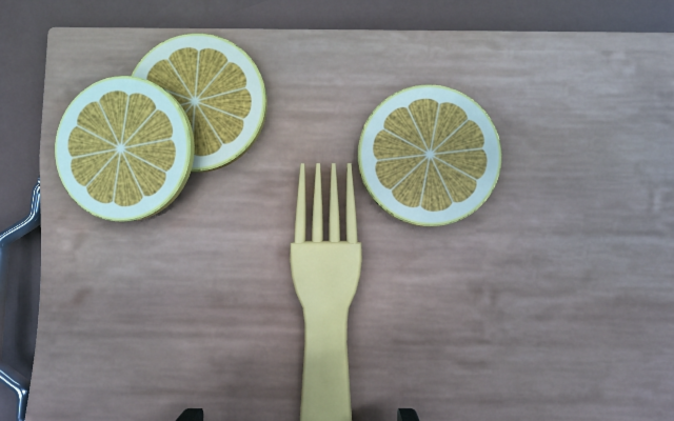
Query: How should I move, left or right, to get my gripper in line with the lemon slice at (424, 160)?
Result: Right
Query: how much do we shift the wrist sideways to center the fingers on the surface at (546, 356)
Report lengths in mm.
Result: Right 96 mm
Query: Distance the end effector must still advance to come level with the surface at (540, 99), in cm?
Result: 1.3 cm
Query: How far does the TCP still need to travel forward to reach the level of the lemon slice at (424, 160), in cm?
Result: 0.7 cm
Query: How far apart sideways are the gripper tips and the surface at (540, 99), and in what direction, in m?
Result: Right 0.098 m
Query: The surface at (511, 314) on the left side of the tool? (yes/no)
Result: No
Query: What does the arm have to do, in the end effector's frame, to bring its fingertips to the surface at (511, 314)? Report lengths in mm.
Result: Right 83 mm, then up 40 mm, then forward 9 mm
